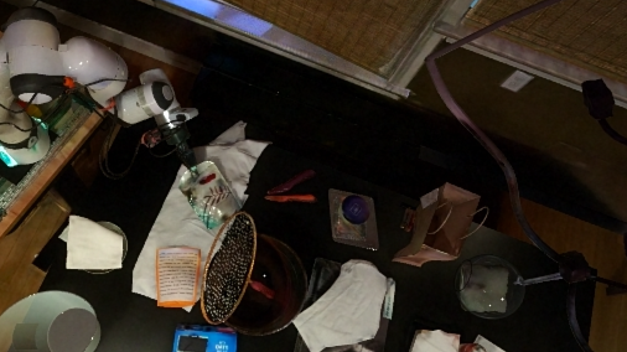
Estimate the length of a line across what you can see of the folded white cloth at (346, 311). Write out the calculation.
Physical size: about 19.8 cm
Edges: (325, 292), (374, 336)
Size in the image = sqrt((374 - 325)^2 + (336 - 292)^2) = 66 px
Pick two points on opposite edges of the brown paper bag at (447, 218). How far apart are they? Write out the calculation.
Physical size: about 24.5 cm
Edges: (429, 260), (462, 188)
Size in the image = sqrt((462 - 429)^2 + (260 - 188)^2) = 79 px
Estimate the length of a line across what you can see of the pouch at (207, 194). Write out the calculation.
Physical size: about 14.3 cm
Edges: (191, 206), (226, 181)
Size in the image = sqrt((226 - 191)^2 + (206 - 181)^2) = 43 px
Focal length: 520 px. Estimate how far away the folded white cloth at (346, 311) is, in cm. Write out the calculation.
Distance = focal length * physical size / size in the image = 520 * 19.8 / 66 = 156.0 cm
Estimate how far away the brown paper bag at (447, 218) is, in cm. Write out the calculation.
Distance = focal length * physical size / size in the image = 520 * 24.5 / 79 = 161.3 cm
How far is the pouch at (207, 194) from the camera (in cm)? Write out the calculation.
Distance = focal length * physical size / size in the image = 520 * 14.3 / 43 = 172.9 cm
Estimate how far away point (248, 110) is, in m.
2.22
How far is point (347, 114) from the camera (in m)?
2.26
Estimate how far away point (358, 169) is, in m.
2.68
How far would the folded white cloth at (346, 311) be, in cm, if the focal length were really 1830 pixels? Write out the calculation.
Distance = focal length * physical size / size in the image = 1830 * 19.8 / 66 = 549.0 cm
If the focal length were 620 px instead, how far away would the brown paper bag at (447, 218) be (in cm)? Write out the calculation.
Distance = focal length * physical size / size in the image = 620 * 24.5 / 79 = 192.3 cm
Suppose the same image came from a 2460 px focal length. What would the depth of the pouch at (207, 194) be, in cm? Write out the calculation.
Distance = focal length * physical size / size in the image = 2460 * 14.3 / 43 = 818.1 cm
